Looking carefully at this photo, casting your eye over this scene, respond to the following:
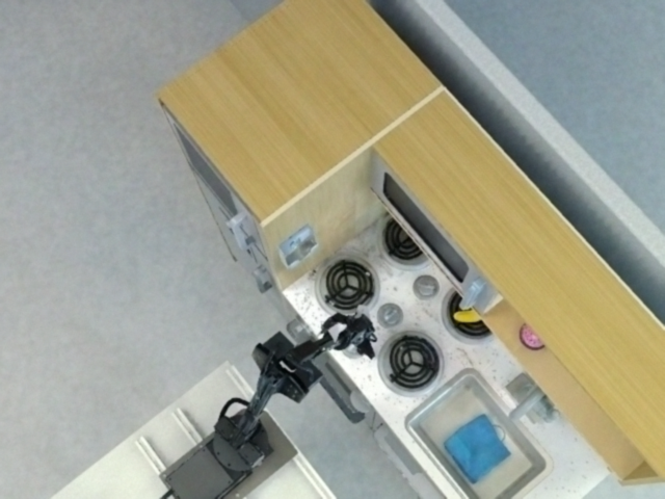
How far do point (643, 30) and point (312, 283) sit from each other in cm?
144.0

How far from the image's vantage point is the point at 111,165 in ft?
8.697

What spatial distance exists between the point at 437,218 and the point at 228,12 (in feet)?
5.014

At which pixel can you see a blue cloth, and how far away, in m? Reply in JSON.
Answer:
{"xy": [469, 448], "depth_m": 1.883}

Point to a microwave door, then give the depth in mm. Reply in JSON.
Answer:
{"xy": [448, 254], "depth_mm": 1595}

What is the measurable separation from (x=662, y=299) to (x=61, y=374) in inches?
62.95

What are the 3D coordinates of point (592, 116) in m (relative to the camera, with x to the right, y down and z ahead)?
(0.745, -0.379, 2.658)

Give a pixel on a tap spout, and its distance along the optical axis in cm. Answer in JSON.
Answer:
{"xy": [515, 416], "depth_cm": 167.3}

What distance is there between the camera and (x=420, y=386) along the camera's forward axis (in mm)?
1840

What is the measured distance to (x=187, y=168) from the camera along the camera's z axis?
2643 mm

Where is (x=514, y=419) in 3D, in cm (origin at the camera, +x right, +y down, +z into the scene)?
(33.1, 30.9, 168.7)

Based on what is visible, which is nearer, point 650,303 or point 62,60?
point 650,303

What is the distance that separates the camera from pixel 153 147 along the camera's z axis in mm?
2663

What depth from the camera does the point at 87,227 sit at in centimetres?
260.2

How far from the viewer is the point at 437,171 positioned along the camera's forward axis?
150.4 centimetres

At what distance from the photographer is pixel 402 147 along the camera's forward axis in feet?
4.976

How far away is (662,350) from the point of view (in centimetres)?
141.7

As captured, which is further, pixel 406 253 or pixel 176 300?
pixel 176 300

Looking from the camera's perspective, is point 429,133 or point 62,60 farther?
point 62,60

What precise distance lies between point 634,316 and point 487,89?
1.527 feet
